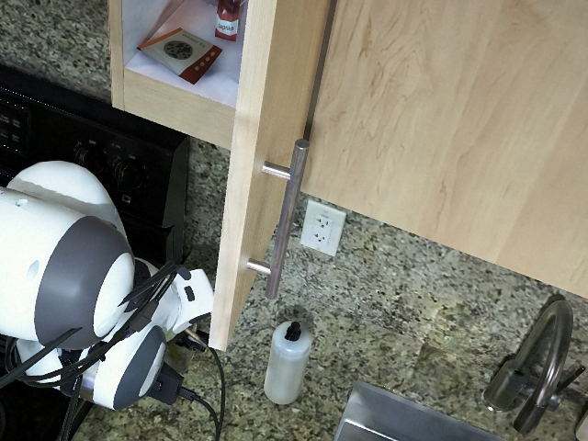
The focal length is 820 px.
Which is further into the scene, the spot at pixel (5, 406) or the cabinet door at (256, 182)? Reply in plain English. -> The more distant is the spot at pixel (5, 406).
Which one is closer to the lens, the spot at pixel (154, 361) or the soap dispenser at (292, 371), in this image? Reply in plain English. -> The spot at pixel (154, 361) is nearer the lens.
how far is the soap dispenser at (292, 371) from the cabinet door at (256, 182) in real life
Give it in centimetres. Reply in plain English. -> Straight line: 73 cm.
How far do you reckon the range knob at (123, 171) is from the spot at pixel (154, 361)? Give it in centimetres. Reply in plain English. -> roughly 44 cm
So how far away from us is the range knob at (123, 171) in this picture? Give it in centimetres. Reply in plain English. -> The range knob at (123, 171) sits about 134 cm away.
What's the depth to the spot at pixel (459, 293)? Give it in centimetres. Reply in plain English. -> Around 143 cm.
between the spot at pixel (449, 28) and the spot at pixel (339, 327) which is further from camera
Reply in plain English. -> The spot at pixel (339, 327).
